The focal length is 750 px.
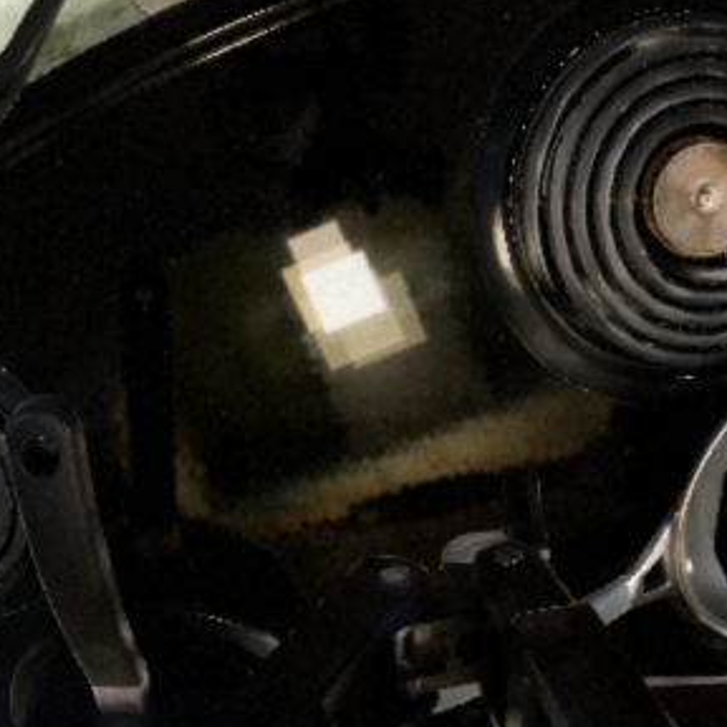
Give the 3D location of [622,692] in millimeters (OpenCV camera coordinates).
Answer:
(29, 37, 76)

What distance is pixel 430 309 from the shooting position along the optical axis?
1.206 feet

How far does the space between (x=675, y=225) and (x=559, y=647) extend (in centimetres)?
30.8

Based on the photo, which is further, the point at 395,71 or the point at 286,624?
the point at 286,624

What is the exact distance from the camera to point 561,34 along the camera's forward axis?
317 mm

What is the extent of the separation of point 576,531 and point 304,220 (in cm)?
24.1

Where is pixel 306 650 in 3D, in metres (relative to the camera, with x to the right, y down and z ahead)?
(-0.008, 0.039, 0.096)

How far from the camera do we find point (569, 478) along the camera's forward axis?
0.410m

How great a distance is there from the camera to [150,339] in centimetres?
36.2

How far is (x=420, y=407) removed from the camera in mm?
387

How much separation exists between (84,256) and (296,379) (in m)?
0.123

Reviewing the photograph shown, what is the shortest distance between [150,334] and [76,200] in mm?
76

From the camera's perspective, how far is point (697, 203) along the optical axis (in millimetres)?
343

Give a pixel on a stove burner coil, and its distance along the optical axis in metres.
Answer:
[715,198], 0.342 metres

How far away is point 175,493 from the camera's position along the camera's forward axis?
1.294 ft

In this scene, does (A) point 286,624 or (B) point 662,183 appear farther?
(A) point 286,624

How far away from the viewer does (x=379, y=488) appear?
0.403 m

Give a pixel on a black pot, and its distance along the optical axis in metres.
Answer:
(71, 708), 0.353 metres

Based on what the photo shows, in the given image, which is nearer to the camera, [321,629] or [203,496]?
[321,629]
